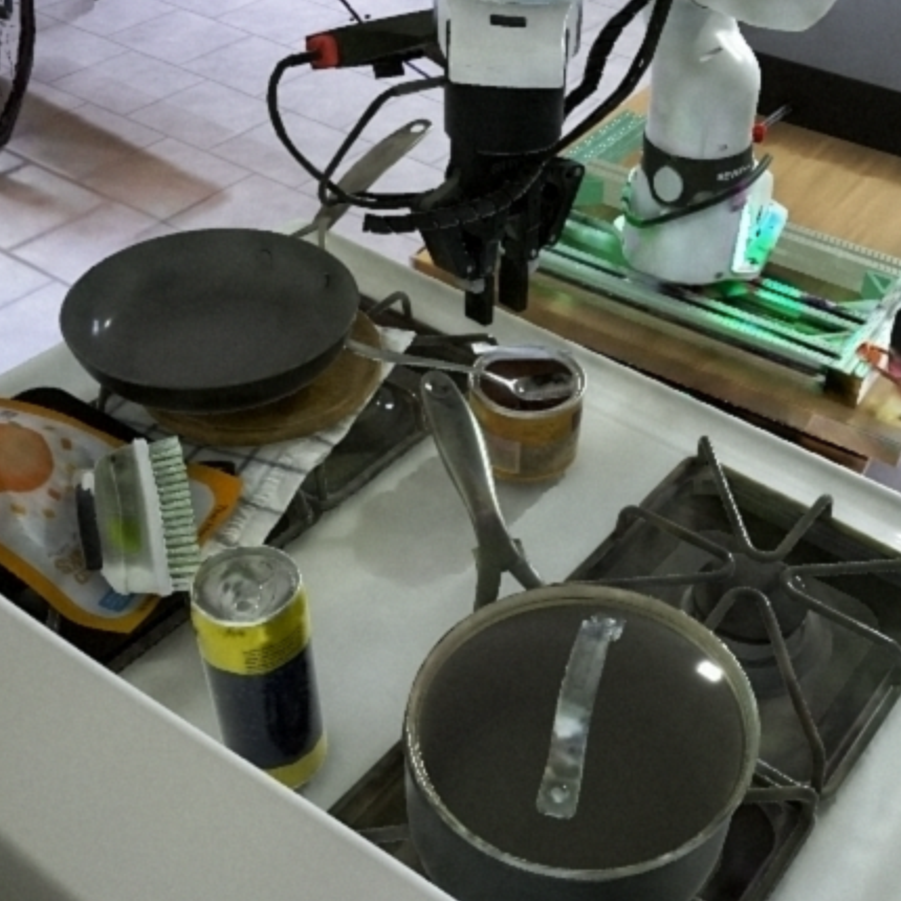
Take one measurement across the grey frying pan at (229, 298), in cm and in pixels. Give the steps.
Physical span ≈ 20.5 cm
Edge pixels: (69, 346), (357, 294)
Span in pixels = √((357 - 69)² + (346 - 294)²) = 293 px
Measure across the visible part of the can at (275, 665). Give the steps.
Physical span ≈ 5.7 cm
Edge pixels: (205, 675), (316, 660)
Span in pixels = √((316 - 205)² + (675 - 660)²) = 112 px
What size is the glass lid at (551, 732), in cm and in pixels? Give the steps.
Physical span ≈ 16.7 cm
Edge pixels: (406, 732), (760, 732)
Span in pixels = 760 - 406 = 354 px
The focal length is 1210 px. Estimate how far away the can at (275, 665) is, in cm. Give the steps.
Depth = focal length × physical span / span in pixels = 1210 × 5.7 / 112 = 61.6 cm
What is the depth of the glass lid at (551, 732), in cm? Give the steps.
Depth = focal length × physical span / span in pixels = 1210 × 16.7 / 354 = 57.1 cm
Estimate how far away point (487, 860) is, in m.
0.526
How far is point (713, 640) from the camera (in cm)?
61.4
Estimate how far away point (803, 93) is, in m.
1.707
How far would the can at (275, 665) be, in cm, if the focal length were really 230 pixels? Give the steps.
Depth = focal length × physical span / span in pixels = 230 × 5.7 / 112 = 11.7 cm
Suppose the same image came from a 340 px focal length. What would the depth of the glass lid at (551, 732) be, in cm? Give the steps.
Depth = focal length × physical span / span in pixels = 340 × 16.7 / 354 = 16.0 cm
